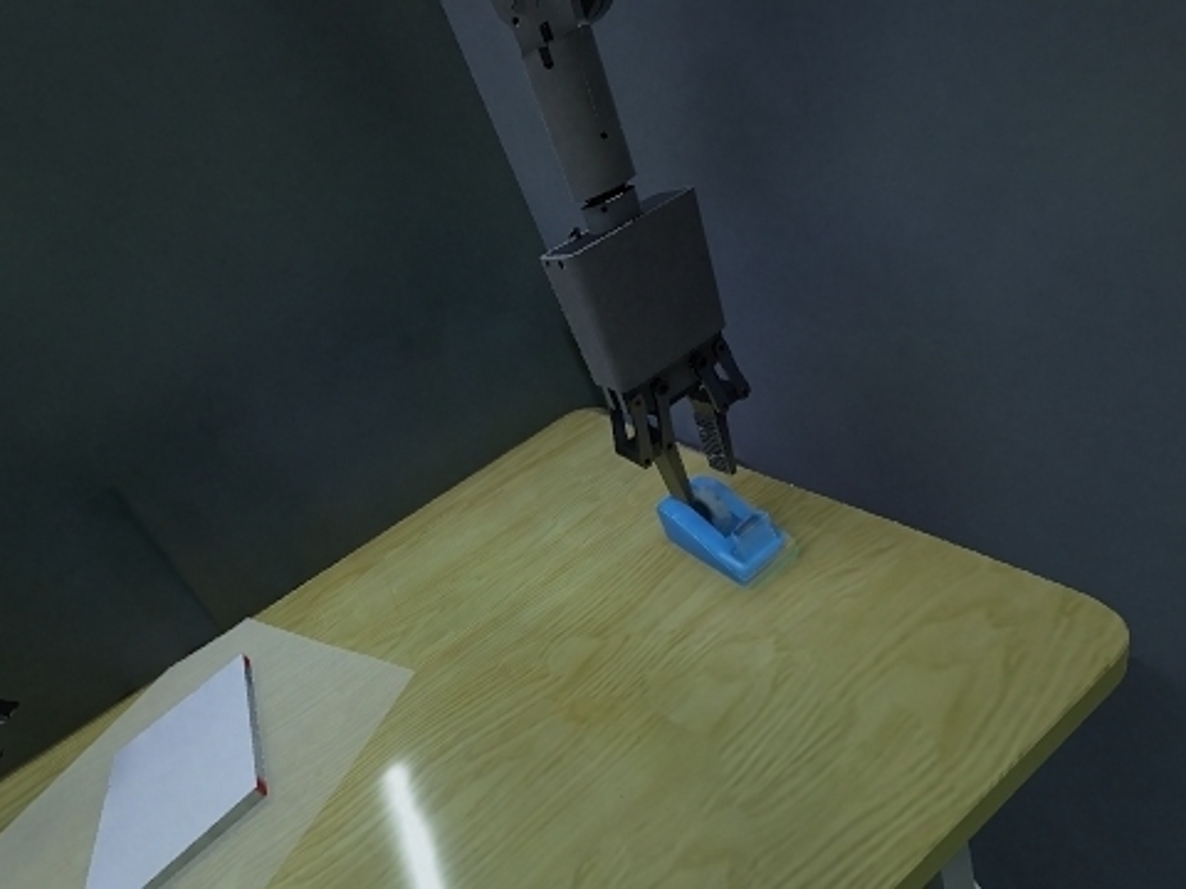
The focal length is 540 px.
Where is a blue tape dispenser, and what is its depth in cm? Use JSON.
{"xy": [759, 539], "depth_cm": 40.5}
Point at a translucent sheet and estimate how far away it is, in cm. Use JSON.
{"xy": [300, 719], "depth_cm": 49.7}
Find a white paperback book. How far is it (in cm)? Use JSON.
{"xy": [193, 793], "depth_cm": 45.6}
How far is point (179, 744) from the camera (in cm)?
52.3
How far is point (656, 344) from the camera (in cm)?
34.7
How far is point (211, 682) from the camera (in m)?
0.587
